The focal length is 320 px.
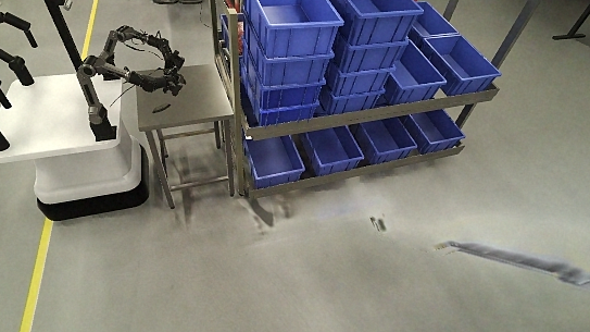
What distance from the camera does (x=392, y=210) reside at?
8.301 ft

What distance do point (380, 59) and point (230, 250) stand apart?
1529 mm

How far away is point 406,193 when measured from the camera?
2.672 meters

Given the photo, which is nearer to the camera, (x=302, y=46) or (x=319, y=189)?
(x=302, y=46)

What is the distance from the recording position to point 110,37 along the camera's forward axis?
6.116ft

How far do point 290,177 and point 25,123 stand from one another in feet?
5.275

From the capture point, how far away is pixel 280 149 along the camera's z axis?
249.6 centimetres

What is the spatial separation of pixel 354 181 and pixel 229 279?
1.307 m

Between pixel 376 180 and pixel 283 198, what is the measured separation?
2.759 feet

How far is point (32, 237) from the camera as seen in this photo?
2058 mm

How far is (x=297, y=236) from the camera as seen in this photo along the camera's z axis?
227.7 centimetres

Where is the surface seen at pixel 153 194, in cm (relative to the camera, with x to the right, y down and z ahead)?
(-109.5, 22.1, 240.5)

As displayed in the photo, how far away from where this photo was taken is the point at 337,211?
8.096 feet

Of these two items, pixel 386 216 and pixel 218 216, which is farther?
pixel 386 216

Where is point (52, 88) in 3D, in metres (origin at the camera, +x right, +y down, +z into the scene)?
(-1.532, -0.487, 1.949)

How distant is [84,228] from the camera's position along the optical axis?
2.148 meters

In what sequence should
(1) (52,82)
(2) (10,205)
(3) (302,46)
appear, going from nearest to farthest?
(3) (302,46)
(1) (52,82)
(2) (10,205)

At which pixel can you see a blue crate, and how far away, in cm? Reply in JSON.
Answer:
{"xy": [268, 101], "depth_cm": 169.8}
